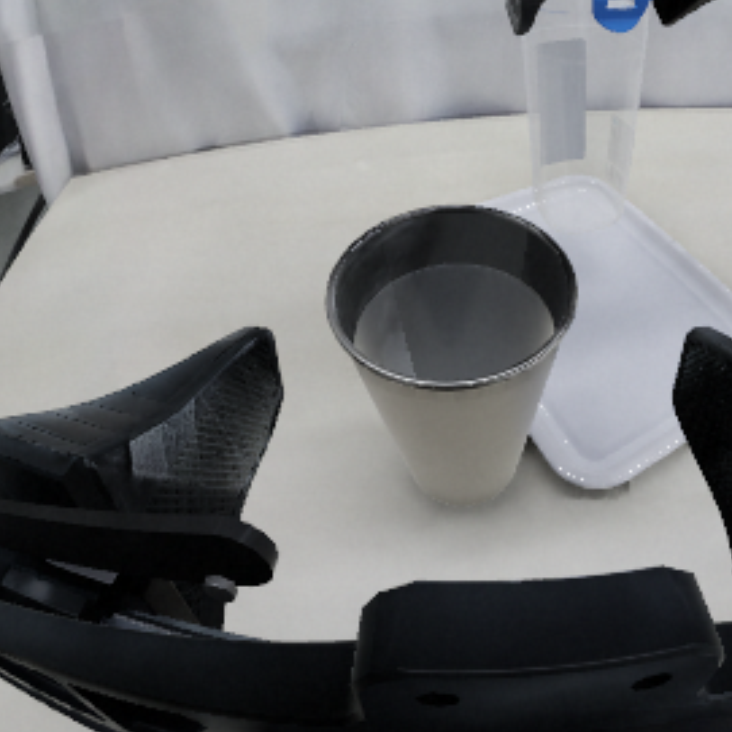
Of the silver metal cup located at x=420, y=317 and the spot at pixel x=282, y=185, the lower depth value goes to the silver metal cup located at x=420, y=317.
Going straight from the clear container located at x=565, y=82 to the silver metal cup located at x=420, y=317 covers 156 millimeters.
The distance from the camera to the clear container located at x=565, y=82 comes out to 228 millimeters.
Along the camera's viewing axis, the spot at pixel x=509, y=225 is 194 millimeters out.
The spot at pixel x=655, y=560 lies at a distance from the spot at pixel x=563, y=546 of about 51 millimeters.
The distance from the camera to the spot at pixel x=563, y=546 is 250 millimeters.
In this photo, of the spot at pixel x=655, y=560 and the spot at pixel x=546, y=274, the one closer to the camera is the spot at pixel x=546, y=274.
